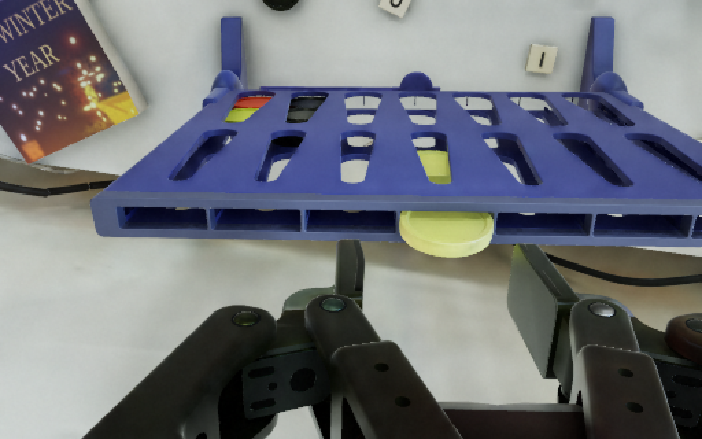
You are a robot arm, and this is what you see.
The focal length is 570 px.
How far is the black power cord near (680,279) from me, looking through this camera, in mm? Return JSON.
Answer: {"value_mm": 471}
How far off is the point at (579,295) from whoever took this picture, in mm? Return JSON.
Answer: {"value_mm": 141}
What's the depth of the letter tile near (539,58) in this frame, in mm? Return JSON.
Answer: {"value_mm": 412}
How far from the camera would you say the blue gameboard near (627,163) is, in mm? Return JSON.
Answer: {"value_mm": 242}
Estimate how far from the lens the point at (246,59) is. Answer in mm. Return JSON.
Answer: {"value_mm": 428}
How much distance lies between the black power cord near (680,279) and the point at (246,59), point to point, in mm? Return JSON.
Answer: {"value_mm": 391}
